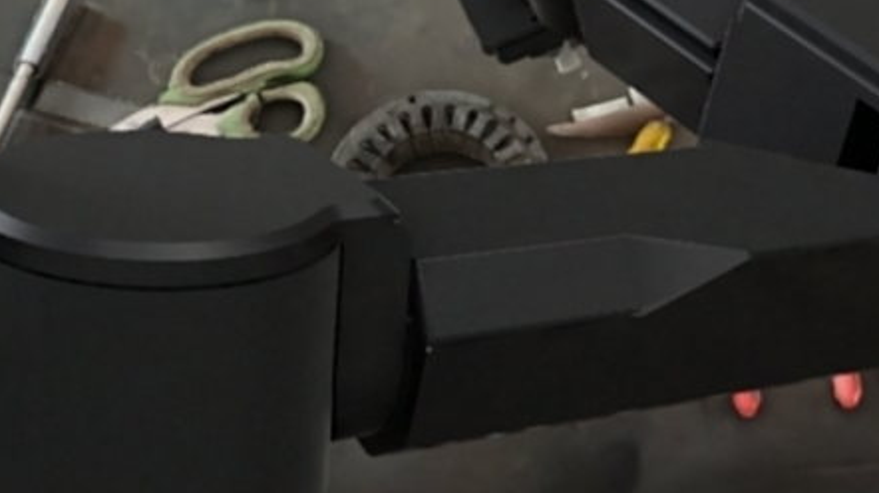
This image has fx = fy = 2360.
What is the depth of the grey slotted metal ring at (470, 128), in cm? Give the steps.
True size ≈ 10.4 cm
Opposite edges: (342, 141), (522, 122)
Apparent size = √((522 - 342)² + (141 - 122)²) = 181 px
Distance = focal length × true size / apparent size = 2360 × 10.4 / 181 = 135.6 cm
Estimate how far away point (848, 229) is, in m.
0.870
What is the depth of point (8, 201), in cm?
73.0
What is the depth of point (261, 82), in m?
1.385
